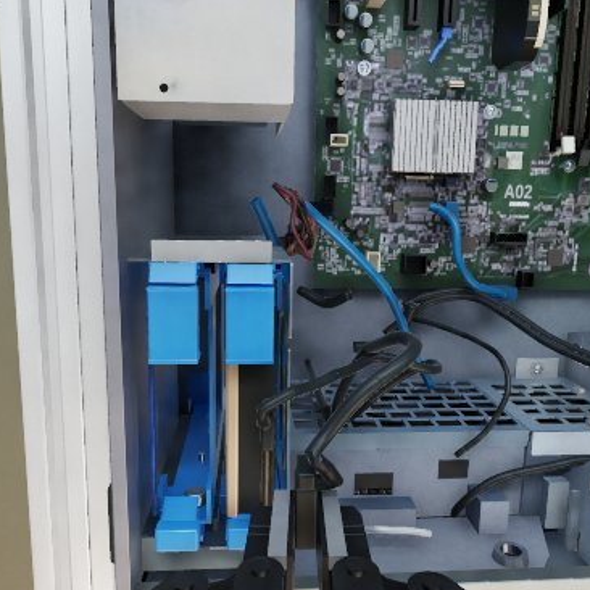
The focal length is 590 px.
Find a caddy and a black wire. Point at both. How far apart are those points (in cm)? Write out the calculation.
Caddy: at (187, 519), depth ~ 23.6 cm
Black wire: at (340, 374), depth ~ 22.7 cm
Difference across the image ~ 8.5 cm
Depth difference = 23.6 - 22.7 = 0.9 cm
Total distance = sqrt(difference across the image**2 + depth difference**2) = sqrt(8.5**2 + 0.9**2) = 8.5 cm
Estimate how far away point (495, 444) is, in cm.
30.7
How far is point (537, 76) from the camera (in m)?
0.356
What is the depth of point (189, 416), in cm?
38.0
